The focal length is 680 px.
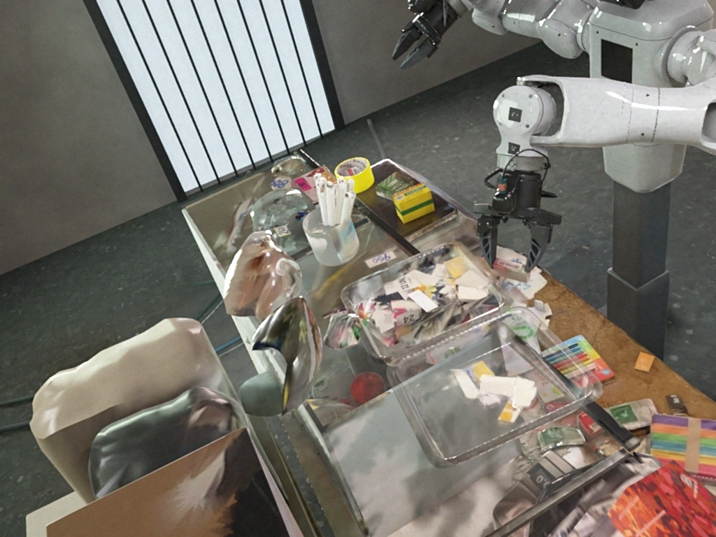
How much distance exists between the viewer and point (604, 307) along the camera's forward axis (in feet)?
8.21

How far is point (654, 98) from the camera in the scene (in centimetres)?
100.4

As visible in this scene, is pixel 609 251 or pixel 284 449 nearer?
pixel 284 449

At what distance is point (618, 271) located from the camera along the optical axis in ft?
5.90

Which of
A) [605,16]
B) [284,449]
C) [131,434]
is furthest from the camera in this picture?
[284,449]

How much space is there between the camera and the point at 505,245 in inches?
117.50

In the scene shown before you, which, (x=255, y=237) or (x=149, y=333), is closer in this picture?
(x=149, y=333)

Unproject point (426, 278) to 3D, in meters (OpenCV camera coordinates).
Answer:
(0.106, 0.016, 1.050)

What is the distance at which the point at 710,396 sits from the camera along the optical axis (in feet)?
7.12

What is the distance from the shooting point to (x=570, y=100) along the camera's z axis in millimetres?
1036

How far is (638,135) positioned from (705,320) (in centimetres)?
165.5

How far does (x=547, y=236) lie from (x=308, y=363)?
45.4 centimetres

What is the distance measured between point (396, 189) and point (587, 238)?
5.176ft

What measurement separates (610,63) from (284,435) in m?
1.70

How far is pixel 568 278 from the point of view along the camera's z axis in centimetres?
273.2

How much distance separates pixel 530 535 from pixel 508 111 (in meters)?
0.62

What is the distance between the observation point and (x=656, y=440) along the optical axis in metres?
1.04

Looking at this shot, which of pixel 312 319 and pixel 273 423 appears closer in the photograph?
pixel 312 319

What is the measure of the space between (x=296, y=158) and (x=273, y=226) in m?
0.24

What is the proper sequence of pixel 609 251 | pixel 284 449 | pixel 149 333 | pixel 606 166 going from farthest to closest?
1. pixel 609 251
2. pixel 284 449
3. pixel 606 166
4. pixel 149 333

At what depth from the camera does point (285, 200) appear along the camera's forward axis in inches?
52.60

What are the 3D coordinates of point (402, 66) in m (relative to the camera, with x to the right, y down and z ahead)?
(0.101, -0.458, 1.530)

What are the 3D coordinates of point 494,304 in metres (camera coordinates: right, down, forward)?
(0.194, 0.051, 0.957)
